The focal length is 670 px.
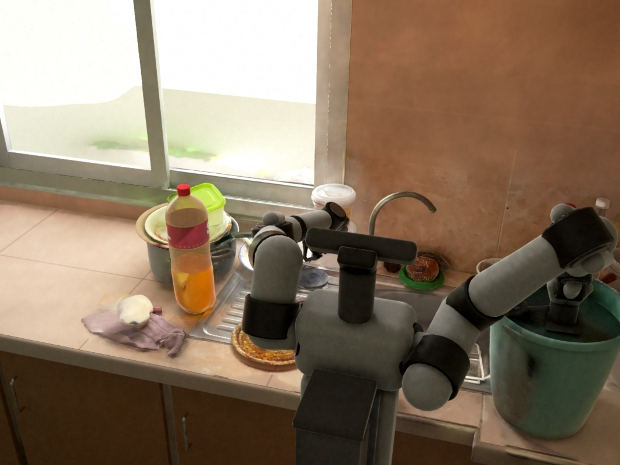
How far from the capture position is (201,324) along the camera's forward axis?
173.6cm

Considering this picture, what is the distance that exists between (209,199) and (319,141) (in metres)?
0.374

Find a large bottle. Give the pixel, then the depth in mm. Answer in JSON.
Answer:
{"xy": [199, 281], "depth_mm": 1702}

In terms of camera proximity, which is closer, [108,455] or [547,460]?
[547,460]

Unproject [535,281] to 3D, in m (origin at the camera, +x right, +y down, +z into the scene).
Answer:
(0.352, 0.077, 1.031)

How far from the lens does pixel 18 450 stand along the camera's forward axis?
1.996 meters

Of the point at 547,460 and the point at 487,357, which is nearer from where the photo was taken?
the point at 547,460

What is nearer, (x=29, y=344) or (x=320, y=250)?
(x=320, y=250)

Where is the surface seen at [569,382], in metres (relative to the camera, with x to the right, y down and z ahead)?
(0.511, 0.294, 1.298)

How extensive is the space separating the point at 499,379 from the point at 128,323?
897 mm

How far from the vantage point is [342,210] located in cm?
164.9

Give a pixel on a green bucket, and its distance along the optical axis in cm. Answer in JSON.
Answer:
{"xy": [563, 368], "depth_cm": 128.1}

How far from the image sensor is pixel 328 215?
1605 mm

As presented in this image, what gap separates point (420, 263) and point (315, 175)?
430 mm

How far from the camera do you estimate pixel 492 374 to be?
1.440m

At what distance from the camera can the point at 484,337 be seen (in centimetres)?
186.1

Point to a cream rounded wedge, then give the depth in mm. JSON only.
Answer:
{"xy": [128, 313], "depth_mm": 1665}

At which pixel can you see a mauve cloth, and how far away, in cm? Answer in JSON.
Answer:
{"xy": [132, 335], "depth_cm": 167.4}

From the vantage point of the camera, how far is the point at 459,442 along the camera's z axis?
1.448m

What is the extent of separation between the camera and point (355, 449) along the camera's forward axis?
1004mm

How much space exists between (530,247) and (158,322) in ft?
3.379
